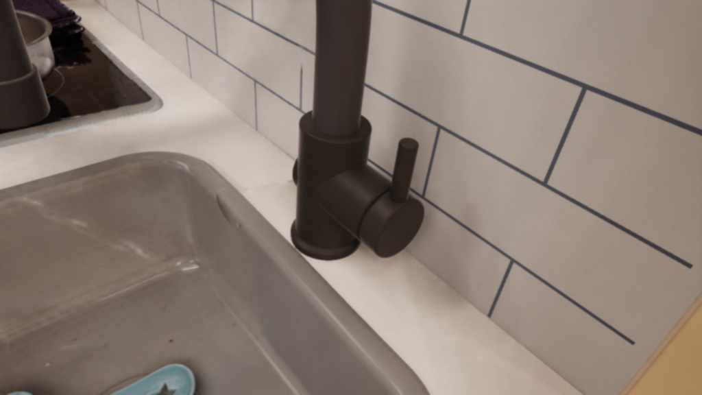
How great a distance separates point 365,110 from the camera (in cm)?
23.1

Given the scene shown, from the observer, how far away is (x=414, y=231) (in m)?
0.205

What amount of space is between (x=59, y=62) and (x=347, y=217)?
31.4 centimetres

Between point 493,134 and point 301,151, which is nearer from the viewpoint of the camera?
point 493,134

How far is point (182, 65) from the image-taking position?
0.390 meters

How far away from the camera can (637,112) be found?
137 mm

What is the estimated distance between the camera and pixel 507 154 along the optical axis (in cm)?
17.6

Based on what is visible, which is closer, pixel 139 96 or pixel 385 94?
pixel 385 94

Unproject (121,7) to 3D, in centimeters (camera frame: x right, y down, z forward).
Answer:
(-22.4, -18.6, 46.0)

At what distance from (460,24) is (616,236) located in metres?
0.092

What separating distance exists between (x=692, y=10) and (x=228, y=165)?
0.237 metres

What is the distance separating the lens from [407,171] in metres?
0.179

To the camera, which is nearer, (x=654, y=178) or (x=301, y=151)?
(x=654, y=178)

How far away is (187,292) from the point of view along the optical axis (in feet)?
0.951

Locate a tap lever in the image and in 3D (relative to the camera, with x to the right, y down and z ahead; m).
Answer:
[387, 236], at (0.015, 0.016, 0.192)

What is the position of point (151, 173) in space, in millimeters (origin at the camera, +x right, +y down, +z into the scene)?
(-119, -15, 282)

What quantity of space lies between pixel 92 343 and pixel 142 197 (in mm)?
86

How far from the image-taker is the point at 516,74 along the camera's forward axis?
163mm
